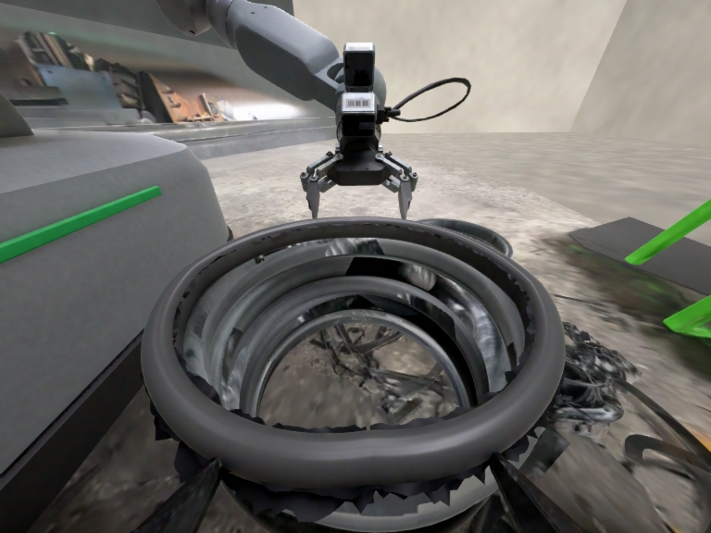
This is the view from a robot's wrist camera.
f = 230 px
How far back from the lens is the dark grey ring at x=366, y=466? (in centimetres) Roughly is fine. Close to 8 cm.
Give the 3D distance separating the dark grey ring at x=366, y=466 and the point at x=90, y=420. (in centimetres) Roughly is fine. Best guess: 26 cm.
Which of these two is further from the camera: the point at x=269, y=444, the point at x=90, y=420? The farther one is the point at x=90, y=420.
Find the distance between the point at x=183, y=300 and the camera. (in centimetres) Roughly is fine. About 16 cm.
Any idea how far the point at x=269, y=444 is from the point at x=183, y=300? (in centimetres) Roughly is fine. Just about 12 cm.
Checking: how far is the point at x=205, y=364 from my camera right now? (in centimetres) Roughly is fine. Roughly 16 cm.
